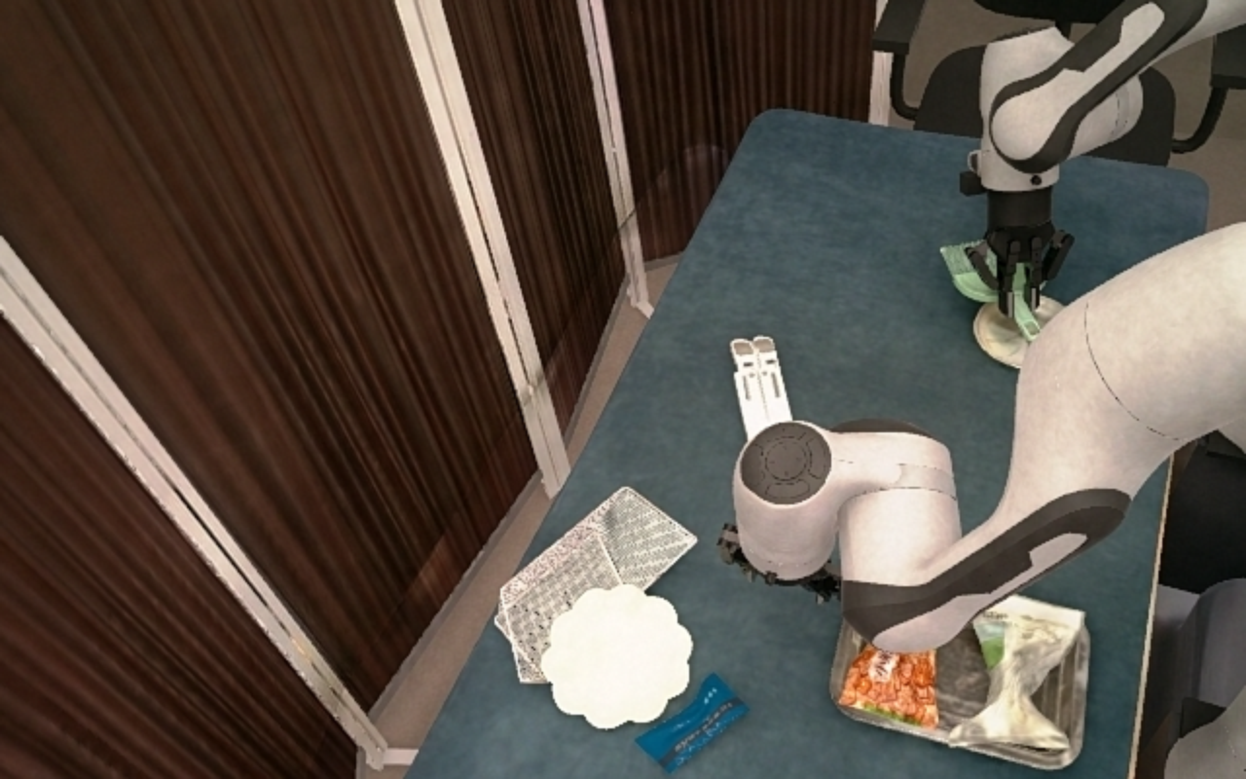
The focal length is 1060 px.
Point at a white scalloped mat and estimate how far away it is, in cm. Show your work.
Position in the image: (604, 657)
Edge pixels: (543, 656), (688, 656)
Span in pixels = 688 - 543 = 145 px
Physical span ≈ 16.7 cm
Distance = focal length * physical span / span in pixels = 1060 * 16.7 / 145 = 122.1 cm
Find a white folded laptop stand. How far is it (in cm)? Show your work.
Position in the image: (756, 359)
Edge pixels: (736, 390), (782, 381)
Span in pixels = sqrt((782 - 736)^2 + (390 - 381)^2) = 47 px
Physical span ≈ 6.4 cm
Distance = focal length * physical span / span in pixels = 1060 * 6.4 / 47 = 144.3 cm
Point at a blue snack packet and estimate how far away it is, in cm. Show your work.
Position in the image: (723, 707)
Edge pixels: (652, 758), (731, 690)
Span in pixels = sqrt((731 - 652)^2 + (758 - 690)^2) = 104 px
Physical span ≈ 11.4 cm
Distance = focal length * physical span / span in pixels = 1060 * 11.4 / 104 = 116.2 cm
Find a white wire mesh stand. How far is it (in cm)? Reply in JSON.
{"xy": [522, 594], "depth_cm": 128.1}
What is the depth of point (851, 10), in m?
2.20
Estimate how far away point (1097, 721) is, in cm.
110.9
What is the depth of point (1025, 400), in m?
0.69
